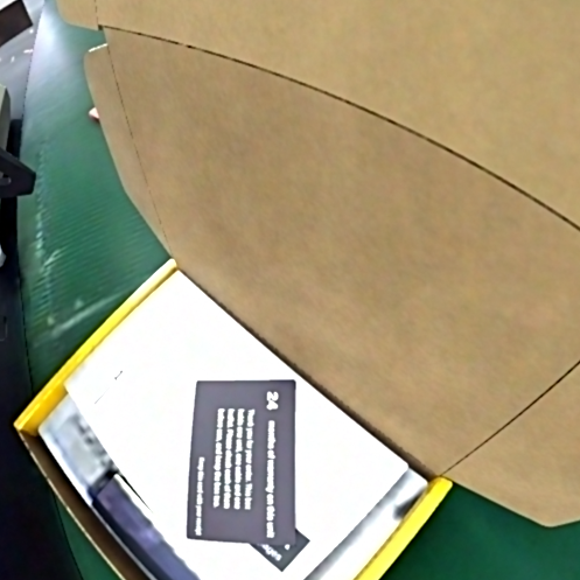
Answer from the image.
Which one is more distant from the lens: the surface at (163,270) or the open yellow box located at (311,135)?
The surface at (163,270)
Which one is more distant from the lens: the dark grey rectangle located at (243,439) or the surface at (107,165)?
The surface at (107,165)
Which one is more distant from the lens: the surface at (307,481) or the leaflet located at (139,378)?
The leaflet located at (139,378)
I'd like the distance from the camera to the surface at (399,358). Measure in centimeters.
13.1 centimeters
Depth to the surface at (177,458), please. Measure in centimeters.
19.5 centimeters
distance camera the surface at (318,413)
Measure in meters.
0.199 meters
